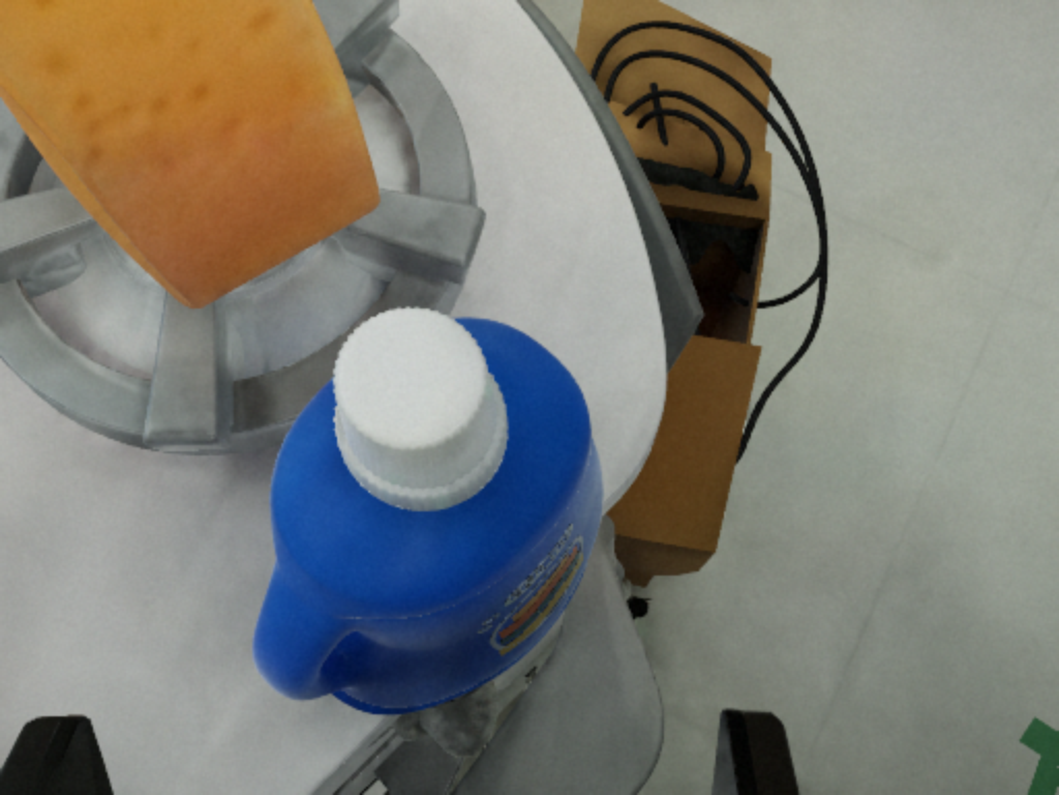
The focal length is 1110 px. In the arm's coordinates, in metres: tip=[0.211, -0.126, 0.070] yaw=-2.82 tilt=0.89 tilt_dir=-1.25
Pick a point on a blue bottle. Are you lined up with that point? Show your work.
Blue bottle: at (352, 586)
Going straight down, the gripper lands at: (472, 740)
Error right in the image ≈ -0.012 m
Error up in the image ≈ 0.019 m
Image right, in the arm's axes = (cos(yaw), sin(yaw)) = (cos(-2.82), sin(-2.82)) = (-0.949, -0.316)
Image up, in the arm's axes = (-sin(yaw), cos(yaw)) = (0.316, -0.949)
Move = error right · image right + error up · image up = -0.012 · (-0.949, -0.316) + 0.019 · (0.316, -0.949) = (0.017, -0.014) m
Goal = tip + move = (0.211, -0.126) + (0.017, -0.014) = (0.228, -0.140) m
Length of the move = √(0.017² + (-0.014)²) = 0.022 m
Lined up (within 0.02 m)? 0.022 ≥ 0.02, so no
